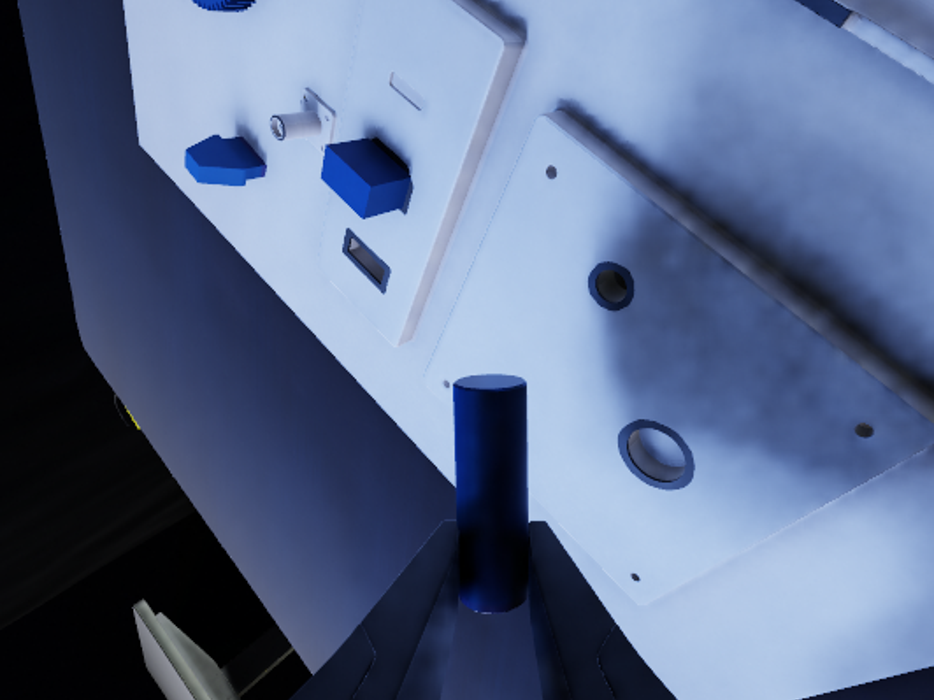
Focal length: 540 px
Q: With 5 in more along my pointing direction, would I still be short of the blue rectangular plug seen at <385, 186>?
A: no
Q: To line the hand up with the blue rectangular plug seen at <385, 186>, how far left or right, and how far up or down? No need to be exact.
A: left by 1 in, up by 2 in
